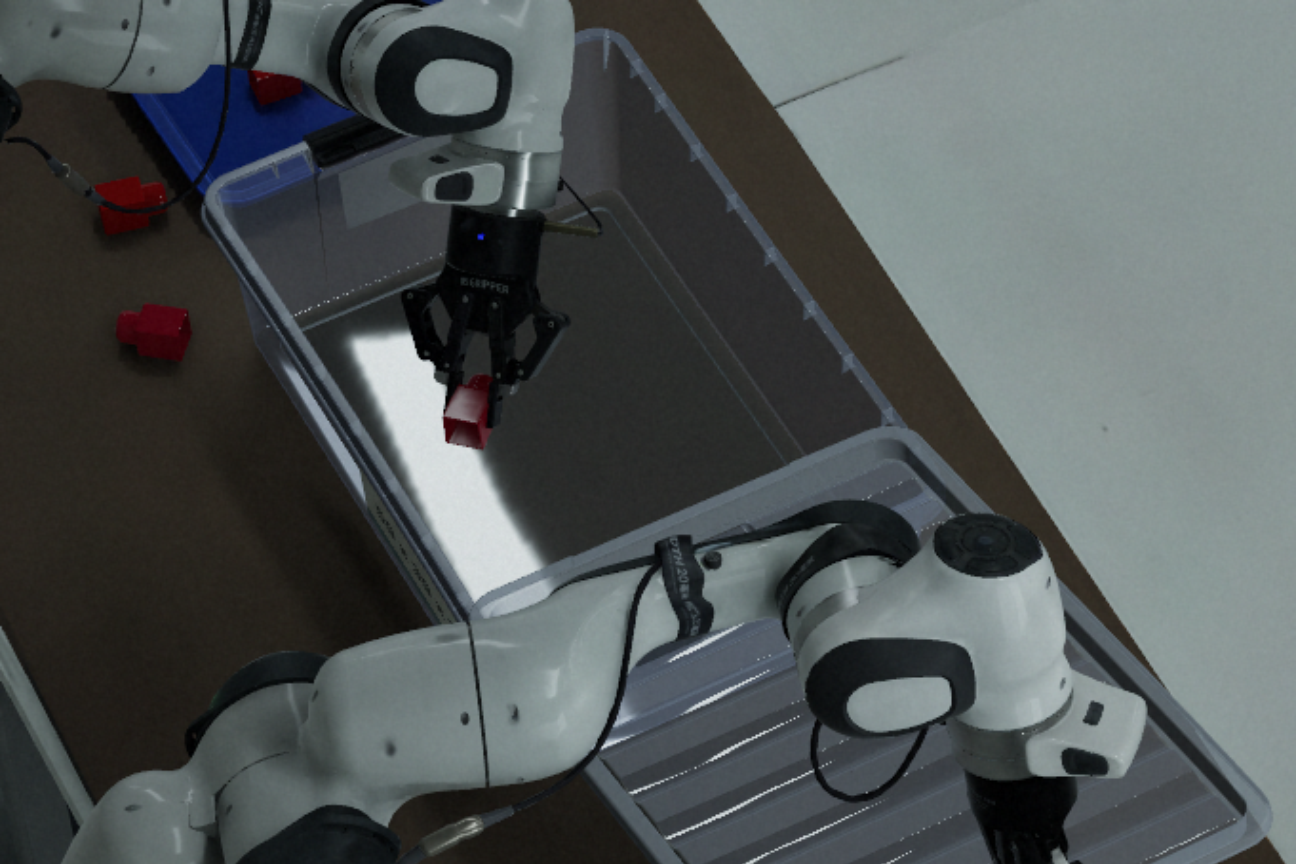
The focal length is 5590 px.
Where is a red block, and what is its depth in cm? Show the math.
Pixel: (469, 431)
Edges: (467, 382), (467, 447)
Size in the image = 447 - 382 = 65 px
True size ~ 5.1 cm
Distance from the camera = focal length * true size / size in the image = 5590 * 5.1 / 65 = 438.6 cm
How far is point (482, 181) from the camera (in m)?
4.367
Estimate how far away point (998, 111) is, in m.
4.791
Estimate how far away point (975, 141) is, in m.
4.769
